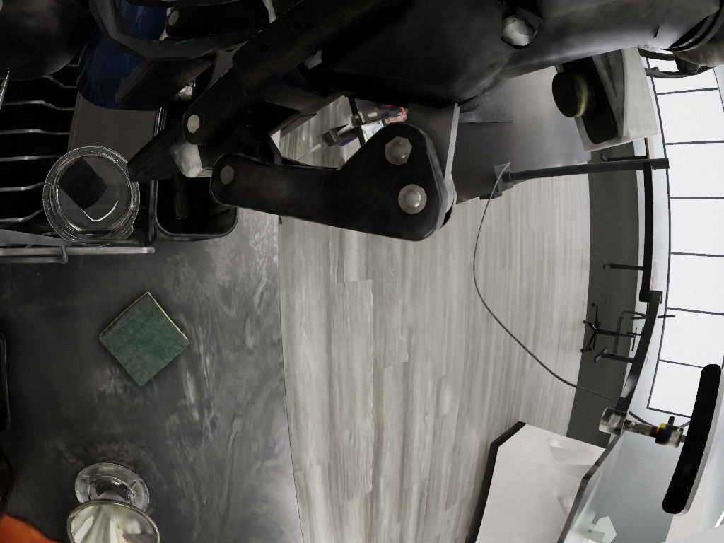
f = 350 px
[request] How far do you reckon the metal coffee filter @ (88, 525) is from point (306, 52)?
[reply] ~473 millimeters
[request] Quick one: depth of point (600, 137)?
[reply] ~116 millimeters
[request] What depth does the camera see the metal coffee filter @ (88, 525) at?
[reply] ~226 millimeters
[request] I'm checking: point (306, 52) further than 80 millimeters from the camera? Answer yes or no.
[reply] no
